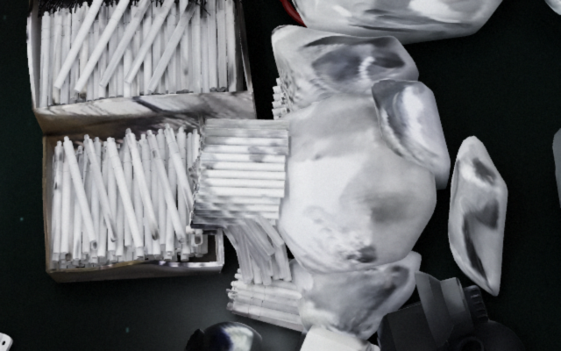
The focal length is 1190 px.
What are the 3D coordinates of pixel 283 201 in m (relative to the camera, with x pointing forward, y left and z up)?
(1.407, -0.004, -0.031)

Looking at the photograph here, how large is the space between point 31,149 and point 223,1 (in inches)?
12.97

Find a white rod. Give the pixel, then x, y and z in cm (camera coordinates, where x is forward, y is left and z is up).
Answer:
(154, 182), at (149.7, 15.8, -0.8)

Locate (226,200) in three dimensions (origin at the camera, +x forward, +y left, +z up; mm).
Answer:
(1400, 63, -29)

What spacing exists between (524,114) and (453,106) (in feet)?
0.301

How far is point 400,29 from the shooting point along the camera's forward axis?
1.539 m

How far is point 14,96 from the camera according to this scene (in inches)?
64.68

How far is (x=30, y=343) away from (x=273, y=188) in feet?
1.239

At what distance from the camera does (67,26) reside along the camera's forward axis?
5.101 feet

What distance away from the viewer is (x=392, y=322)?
1.407 meters

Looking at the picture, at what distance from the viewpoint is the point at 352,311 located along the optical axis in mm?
1409

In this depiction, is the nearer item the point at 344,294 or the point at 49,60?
the point at 344,294

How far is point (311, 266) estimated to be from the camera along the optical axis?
1415 millimetres

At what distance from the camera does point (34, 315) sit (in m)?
1.511

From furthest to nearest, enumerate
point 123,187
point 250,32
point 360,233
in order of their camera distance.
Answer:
point 250,32
point 123,187
point 360,233

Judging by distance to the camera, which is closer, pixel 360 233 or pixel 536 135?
pixel 360 233

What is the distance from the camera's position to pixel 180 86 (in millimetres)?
1510

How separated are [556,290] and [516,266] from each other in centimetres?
5.5
